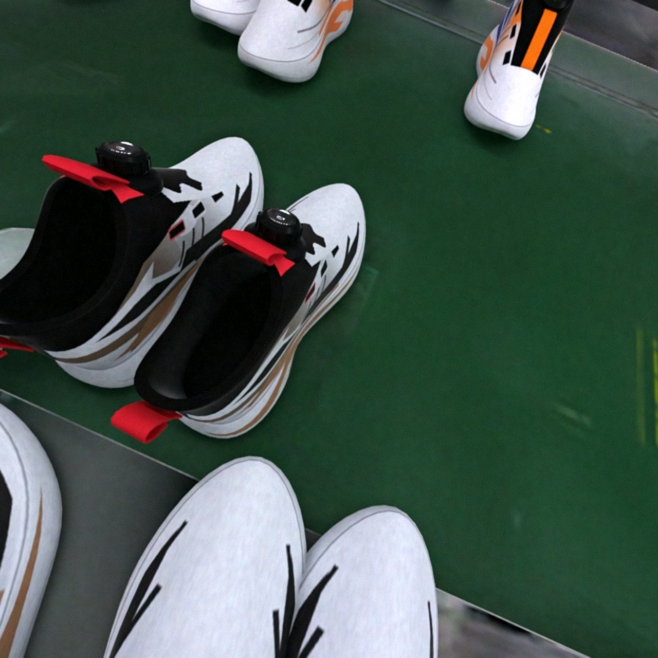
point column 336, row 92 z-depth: 45 cm.
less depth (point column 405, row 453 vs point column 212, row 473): Point column 212, row 473.
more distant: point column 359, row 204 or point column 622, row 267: Point column 622, row 267.
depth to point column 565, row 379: 33 cm.
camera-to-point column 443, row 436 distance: 29 cm.
